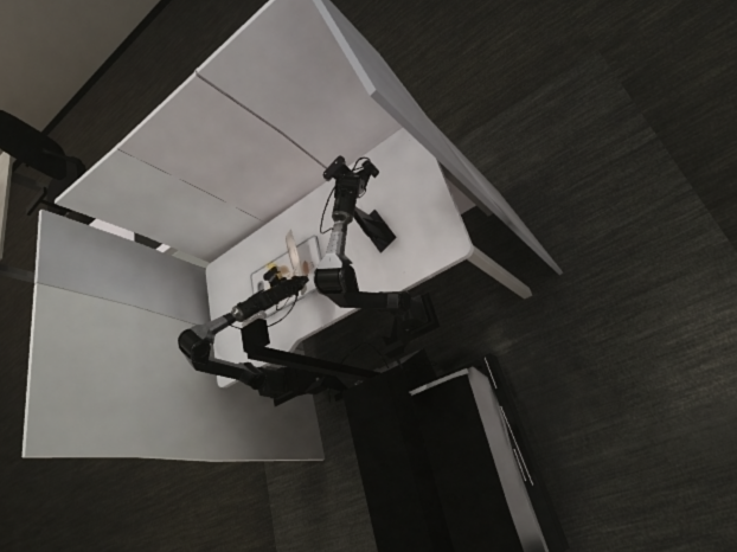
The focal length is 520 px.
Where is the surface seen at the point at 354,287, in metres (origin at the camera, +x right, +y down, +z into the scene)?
(-0.034, 0.028, 1.302)

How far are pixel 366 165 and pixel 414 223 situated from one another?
0.364 m

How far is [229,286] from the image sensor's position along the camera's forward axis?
2244 millimetres

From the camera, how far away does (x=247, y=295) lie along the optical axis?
2.160 m

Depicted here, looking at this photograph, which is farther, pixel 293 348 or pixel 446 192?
pixel 293 348

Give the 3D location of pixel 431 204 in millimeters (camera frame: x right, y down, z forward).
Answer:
(213, -241, 1742)

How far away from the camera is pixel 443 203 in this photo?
1.716m

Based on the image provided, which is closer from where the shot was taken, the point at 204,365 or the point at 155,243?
the point at 204,365

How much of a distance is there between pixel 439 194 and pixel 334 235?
0.554 m

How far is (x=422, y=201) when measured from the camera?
176.8 centimetres

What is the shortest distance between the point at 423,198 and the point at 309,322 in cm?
61.4

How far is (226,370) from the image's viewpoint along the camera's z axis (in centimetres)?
167.6

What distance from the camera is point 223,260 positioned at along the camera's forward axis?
2.318m

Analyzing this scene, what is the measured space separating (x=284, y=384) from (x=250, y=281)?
20.60 inches

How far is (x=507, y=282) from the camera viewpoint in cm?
204.3

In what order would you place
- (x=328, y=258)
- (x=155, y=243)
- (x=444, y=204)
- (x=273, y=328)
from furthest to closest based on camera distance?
1. (x=155, y=243)
2. (x=273, y=328)
3. (x=444, y=204)
4. (x=328, y=258)

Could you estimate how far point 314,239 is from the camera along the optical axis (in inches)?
78.86
